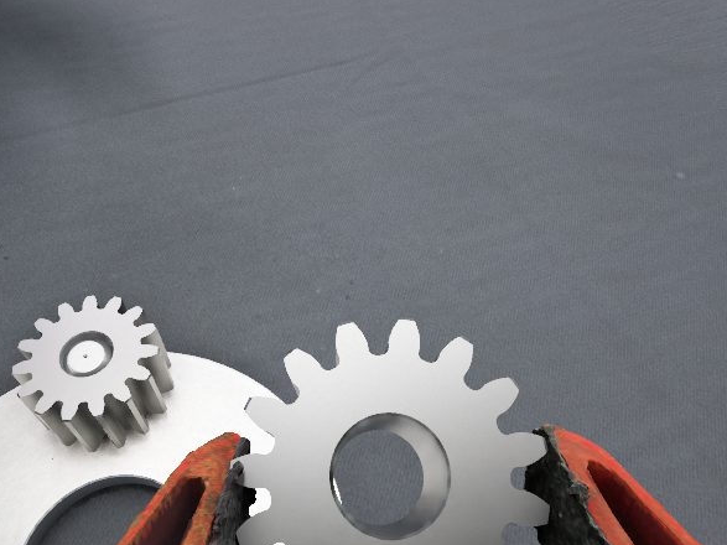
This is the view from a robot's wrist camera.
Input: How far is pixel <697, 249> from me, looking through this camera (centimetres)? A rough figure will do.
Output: 27
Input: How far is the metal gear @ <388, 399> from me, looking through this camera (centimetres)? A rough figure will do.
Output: 8
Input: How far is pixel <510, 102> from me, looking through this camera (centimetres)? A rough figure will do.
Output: 32
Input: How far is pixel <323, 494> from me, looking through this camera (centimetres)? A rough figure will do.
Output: 8
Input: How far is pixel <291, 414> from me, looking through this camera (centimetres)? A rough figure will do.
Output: 8
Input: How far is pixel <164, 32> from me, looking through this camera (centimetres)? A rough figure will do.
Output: 34
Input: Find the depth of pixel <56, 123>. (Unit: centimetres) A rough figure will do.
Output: 29
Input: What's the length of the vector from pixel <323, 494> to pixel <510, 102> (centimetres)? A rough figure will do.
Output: 28
